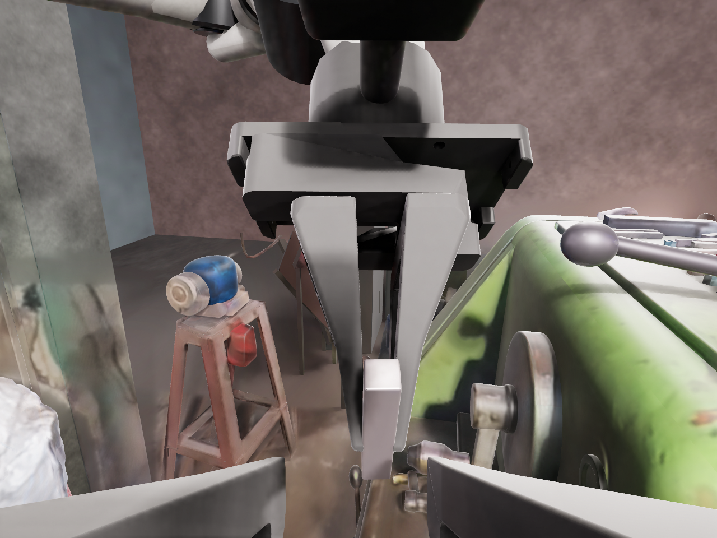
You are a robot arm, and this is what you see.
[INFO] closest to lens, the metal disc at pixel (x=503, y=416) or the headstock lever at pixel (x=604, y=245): headstock lever
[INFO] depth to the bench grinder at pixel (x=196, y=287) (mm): 1242
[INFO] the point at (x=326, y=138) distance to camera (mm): 138
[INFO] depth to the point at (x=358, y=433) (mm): 129
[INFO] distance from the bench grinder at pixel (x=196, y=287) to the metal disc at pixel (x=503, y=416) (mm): 1023
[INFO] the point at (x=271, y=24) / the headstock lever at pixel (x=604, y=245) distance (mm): 259
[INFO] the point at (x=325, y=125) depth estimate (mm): 141
